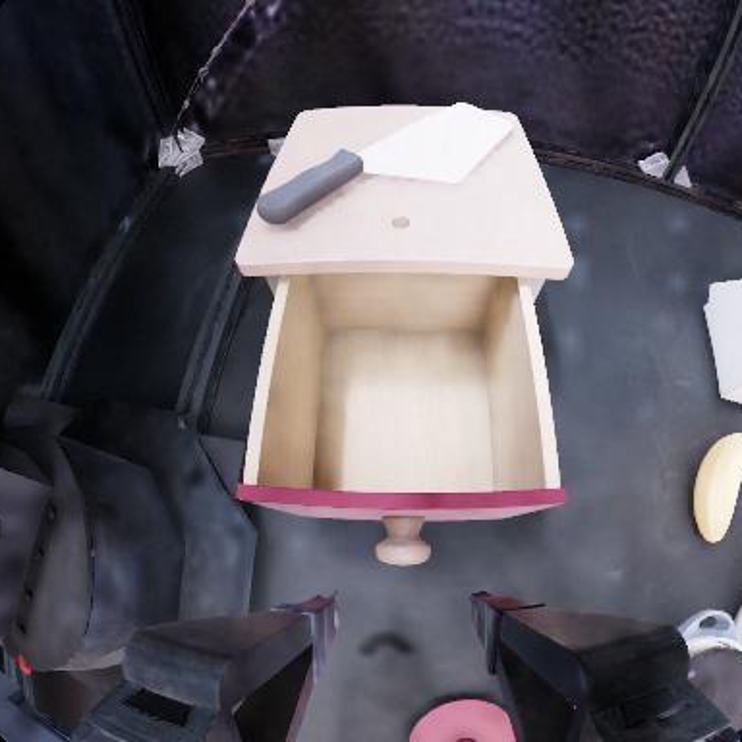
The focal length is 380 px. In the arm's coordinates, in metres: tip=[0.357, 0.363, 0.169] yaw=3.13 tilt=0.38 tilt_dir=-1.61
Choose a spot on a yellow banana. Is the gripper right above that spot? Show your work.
Yellow banana: pixel (717, 484)
Spot straight below the gripper: (404, 578)
Offset right in the image ≈ 0.204 m
Offset up in the image ≈ 0.035 m
Image right, in the arm's axes = (cos(yaw), sin(yaw)) = (cos(3.13), sin(3.13)) = (-1.000, 0.012)
Image up, in the arm's axes = (-sin(yaw), cos(yaw)) = (-0.012, -1.000)
Move = offset right · image right + offset up · image up = 0.204 · (-1.000, 0.012) + 0.035 · (-0.012, -1.000) = (-0.204, -0.033) m
Target = tip + move = (0.357, 0.363) + (-0.204, -0.033) = (0.153, 0.330) m
Distance to move = √((-0.204)² + (-0.033)²) = 0.207 m
Lined up (within 0.02 m)? 0.207 ≥ 0.02, so no
